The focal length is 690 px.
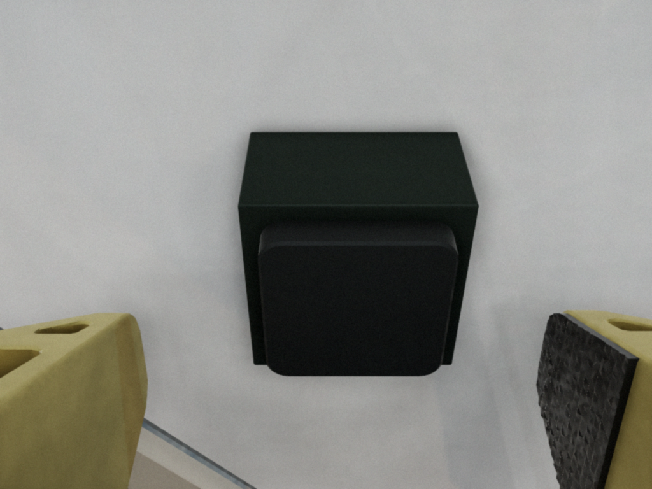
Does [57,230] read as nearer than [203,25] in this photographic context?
No

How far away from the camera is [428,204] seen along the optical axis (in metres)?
0.091

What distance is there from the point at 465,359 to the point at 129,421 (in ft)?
0.237

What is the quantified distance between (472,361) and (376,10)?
0.075 meters

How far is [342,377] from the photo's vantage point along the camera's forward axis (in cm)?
14.3

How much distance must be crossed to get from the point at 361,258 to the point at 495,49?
0.118ft

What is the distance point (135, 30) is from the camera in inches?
3.79

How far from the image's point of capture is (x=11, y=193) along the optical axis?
0.373ft

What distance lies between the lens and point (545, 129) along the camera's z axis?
0.106 meters

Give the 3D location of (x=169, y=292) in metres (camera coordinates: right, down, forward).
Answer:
(-0.029, 0.009, 0.128)

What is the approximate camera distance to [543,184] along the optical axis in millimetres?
113

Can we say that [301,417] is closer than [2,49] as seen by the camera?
No

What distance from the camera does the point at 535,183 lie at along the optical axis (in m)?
0.113

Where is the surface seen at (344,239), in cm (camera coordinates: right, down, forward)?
(0.2, -0.1, 9.0)

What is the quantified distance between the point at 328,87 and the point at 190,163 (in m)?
0.026

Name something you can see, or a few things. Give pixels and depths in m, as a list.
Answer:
- small black toy brick (377, 212): 0.092 m

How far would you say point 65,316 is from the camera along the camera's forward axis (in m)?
0.132

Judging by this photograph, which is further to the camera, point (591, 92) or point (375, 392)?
point (375, 392)
